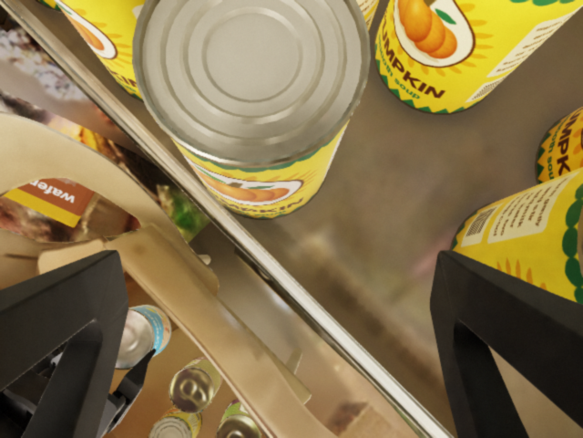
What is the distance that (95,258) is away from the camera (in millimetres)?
89

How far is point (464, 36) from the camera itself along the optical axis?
14.8 cm

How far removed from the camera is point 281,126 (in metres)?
0.114

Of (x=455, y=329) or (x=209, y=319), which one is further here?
(x=209, y=319)

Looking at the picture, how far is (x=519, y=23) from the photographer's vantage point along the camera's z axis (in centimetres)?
13.5

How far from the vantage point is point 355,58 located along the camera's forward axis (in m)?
0.117

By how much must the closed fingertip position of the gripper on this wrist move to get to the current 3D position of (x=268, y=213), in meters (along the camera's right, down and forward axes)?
(-0.006, -0.014, 0.082)

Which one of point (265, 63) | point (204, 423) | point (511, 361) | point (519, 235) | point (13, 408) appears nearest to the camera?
point (511, 361)

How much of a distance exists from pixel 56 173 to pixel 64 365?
1.681ft

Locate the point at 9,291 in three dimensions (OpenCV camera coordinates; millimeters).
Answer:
(-39, 10, 69)

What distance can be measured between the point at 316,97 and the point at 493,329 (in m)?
0.066

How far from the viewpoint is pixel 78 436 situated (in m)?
0.082

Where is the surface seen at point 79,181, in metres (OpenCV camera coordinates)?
(-0.237, -0.042, 0.559)

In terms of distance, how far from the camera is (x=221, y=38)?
118 millimetres

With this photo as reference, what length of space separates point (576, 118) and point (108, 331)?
176mm

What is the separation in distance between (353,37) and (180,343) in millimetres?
677

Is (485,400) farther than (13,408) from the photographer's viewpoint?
No

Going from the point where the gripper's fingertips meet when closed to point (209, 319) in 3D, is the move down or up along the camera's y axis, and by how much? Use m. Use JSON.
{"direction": "down", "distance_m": 0.106}

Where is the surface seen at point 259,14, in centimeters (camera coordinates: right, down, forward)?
(-0.8, -4.9, 11.9)

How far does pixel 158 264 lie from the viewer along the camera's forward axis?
1.949 feet

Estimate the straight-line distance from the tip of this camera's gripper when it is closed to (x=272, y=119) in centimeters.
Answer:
3.7

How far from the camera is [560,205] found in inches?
4.90

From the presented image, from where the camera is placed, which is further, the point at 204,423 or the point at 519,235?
the point at 204,423

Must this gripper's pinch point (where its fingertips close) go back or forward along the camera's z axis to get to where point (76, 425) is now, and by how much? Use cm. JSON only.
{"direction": "back", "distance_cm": 2.1}

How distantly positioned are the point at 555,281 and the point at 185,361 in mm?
671

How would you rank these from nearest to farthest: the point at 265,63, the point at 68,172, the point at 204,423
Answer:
the point at 265,63 → the point at 68,172 → the point at 204,423
